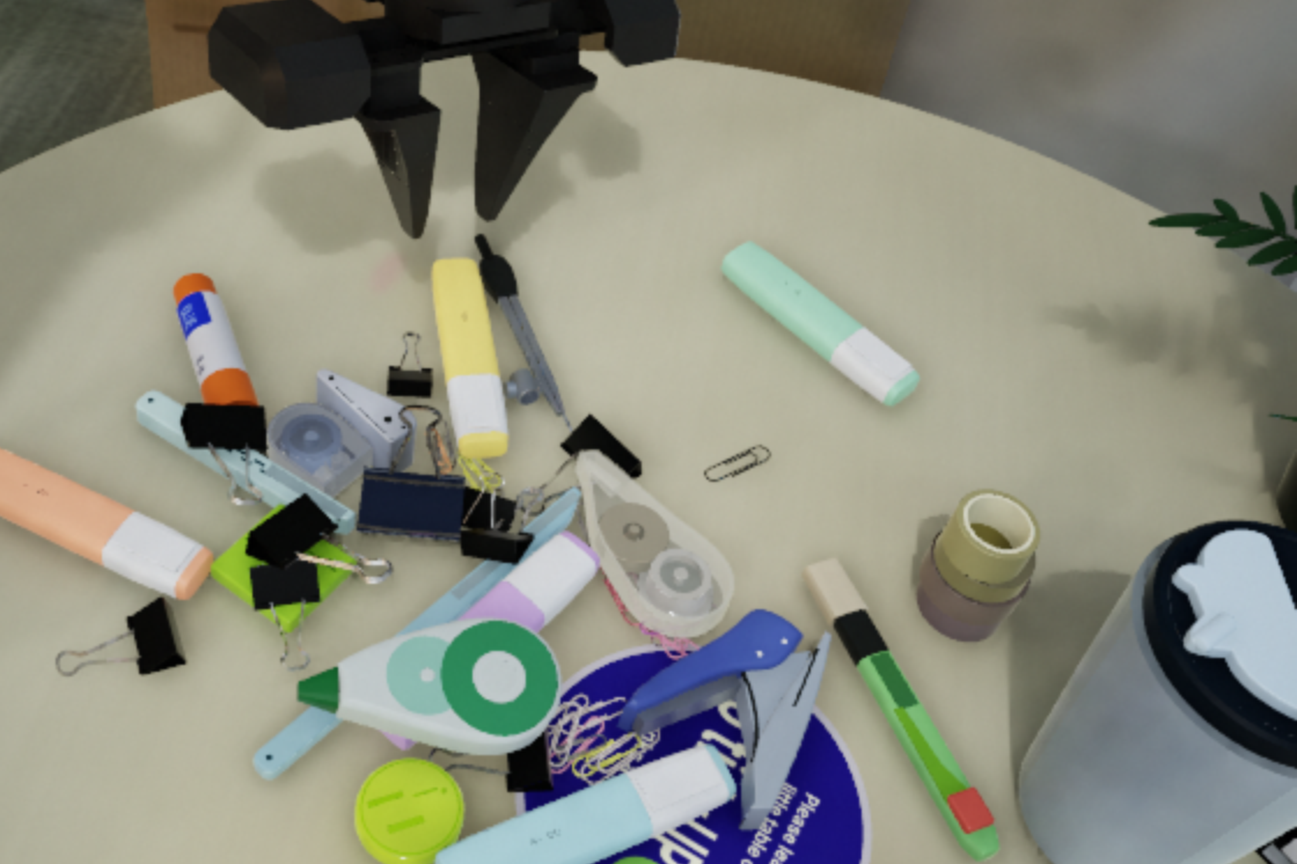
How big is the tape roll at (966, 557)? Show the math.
Physical size: about 3.7 cm
Edges: (965, 574), (1016, 498)
Size in the image = sqrt((1016 - 965)^2 + (574 - 498)^2) = 92 px
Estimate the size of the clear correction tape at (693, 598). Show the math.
Physical size: about 7.5 cm
Edges: (583, 507), (722, 620)
Size in the image = sqrt((722 - 583)^2 + (620 - 507)^2) = 179 px
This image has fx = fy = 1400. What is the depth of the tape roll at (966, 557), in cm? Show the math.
Distance = focal length * physical size / size in the image = 1400 * 3.7 / 92 = 56.3 cm
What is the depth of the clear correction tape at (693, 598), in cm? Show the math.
Distance = focal length * physical size / size in the image = 1400 * 7.5 / 179 = 58.7 cm
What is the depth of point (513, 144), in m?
0.581
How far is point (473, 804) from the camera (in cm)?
50.6
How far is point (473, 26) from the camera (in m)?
0.524
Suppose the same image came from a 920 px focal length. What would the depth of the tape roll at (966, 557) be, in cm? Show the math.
Distance = focal length * physical size / size in the image = 920 * 3.7 / 92 = 37.0 cm
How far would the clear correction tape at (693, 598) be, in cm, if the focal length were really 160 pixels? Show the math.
Distance = focal length * physical size / size in the image = 160 * 7.5 / 179 = 6.7 cm
